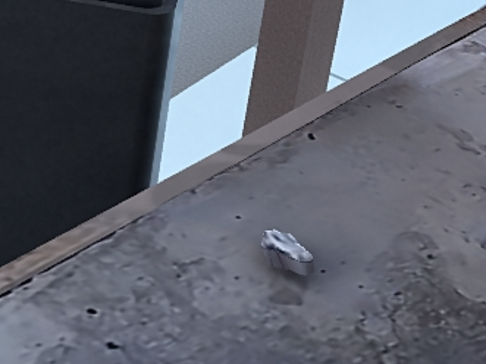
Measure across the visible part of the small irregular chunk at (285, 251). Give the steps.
Actual span ≈ 2.6 cm
Opposite edges: (261, 244), (312, 259)
Span in pixels = sqrt((312 - 261)^2 + (259 - 244)^2) = 53 px
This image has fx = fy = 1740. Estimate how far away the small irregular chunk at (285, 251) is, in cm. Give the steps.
Depth = focal length * actual span / span in pixels = 1740 * 2.6 / 53 = 85.4 cm
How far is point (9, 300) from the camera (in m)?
0.797
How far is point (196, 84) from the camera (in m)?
2.749
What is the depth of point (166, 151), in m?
2.565
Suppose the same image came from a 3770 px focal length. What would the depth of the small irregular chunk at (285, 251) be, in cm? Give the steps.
Depth = focal length * actual span / span in pixels = 3770 * 2.6 / 53 = 184.9 cm
